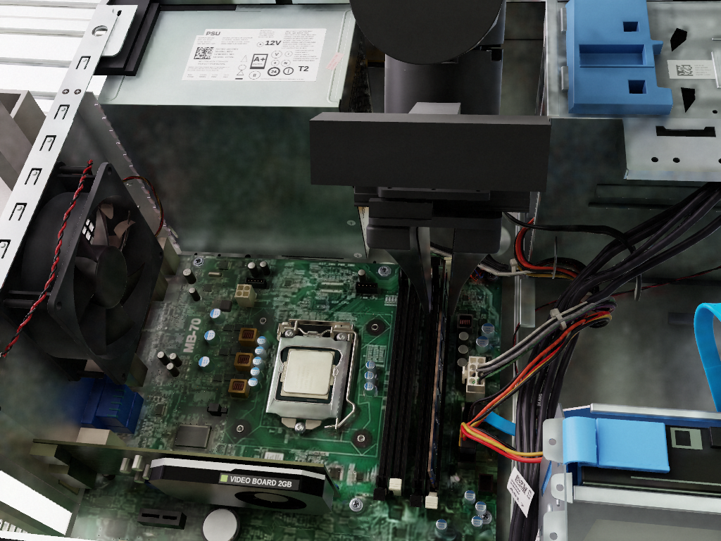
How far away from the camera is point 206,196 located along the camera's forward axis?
48.7 centimetres

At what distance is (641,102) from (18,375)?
13.37 inches

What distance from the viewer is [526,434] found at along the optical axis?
395 millimetres

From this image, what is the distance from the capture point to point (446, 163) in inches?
11.19

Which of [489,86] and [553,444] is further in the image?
[489,86]

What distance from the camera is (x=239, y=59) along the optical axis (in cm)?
42.9

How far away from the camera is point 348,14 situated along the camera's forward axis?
1.444 feet

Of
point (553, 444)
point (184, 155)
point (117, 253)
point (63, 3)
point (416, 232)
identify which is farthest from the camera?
point (63, 3)

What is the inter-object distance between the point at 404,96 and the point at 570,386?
0.703 ft

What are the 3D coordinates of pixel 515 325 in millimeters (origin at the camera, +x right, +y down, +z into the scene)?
(100, 36, 488)

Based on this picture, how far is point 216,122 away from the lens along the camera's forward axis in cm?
42.4

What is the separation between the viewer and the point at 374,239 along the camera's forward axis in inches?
13.73

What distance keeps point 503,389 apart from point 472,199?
0.125 m

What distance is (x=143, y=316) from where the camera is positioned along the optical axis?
0.453 metres

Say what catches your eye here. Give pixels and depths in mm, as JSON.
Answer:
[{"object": "black cable", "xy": [619, 234], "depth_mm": 409}, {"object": "cpu chip", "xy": [303, 382], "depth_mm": 465}, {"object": "installed ram module", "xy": [443, 325], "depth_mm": 452}]

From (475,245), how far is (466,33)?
0.337ft

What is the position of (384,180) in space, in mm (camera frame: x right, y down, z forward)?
(9, -35, 290)

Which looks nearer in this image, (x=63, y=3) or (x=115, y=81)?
(x=115, y=81)
